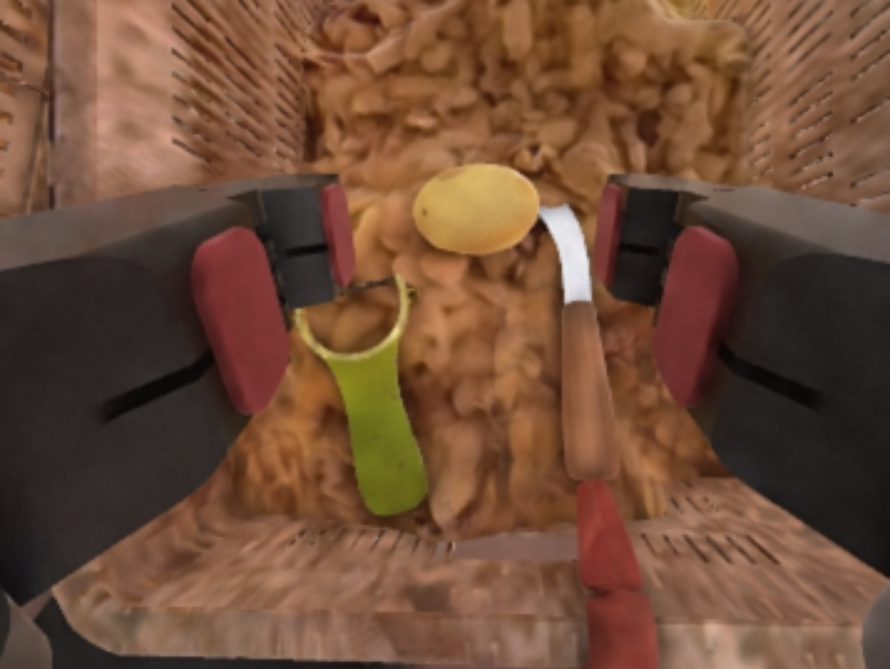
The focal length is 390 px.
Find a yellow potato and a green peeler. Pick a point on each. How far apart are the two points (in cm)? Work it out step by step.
Yellow potato: pixel (488, 222), depth ≈ 19.9 cm
Green peeler: pixel (379, 438), depth ≈ 19.1 cm
Difference in the image plane ≈ 12.1 cm
Depth difference = 19.9 − 19.1 = 0.8 cm
Total distance = √(difference in the image plane² + depth difference²) = √(12.1² + 0.8²) = 12.1 cm
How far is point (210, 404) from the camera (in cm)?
6.5
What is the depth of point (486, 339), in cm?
22.2
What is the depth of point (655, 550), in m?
0.180
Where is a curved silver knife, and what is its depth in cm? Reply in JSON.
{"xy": [585, 419], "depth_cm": 19.5}
